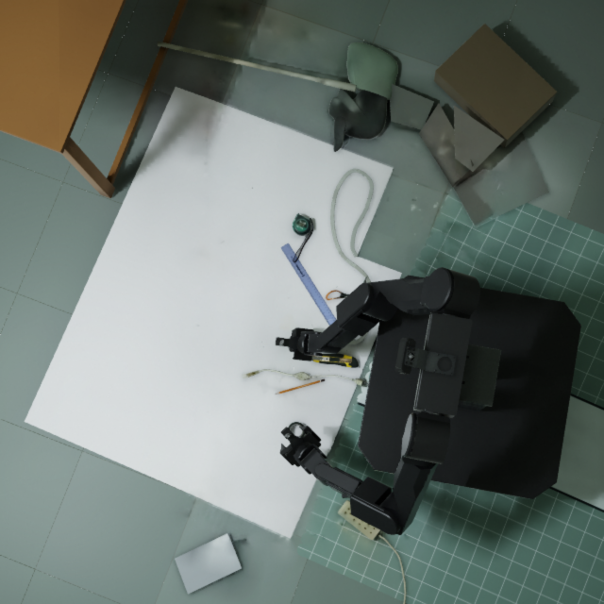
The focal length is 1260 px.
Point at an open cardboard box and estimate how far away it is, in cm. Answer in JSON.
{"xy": [472, 76], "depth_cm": 409.0}
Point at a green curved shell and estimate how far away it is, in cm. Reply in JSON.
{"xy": [360, 64], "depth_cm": 415.4}
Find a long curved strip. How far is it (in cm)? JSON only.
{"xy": [335, 239], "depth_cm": 413.8}
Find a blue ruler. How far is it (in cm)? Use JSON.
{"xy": [315, 293], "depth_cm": 412.0}
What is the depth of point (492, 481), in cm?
377.2
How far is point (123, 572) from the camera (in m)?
4.03
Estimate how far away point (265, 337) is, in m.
4.11
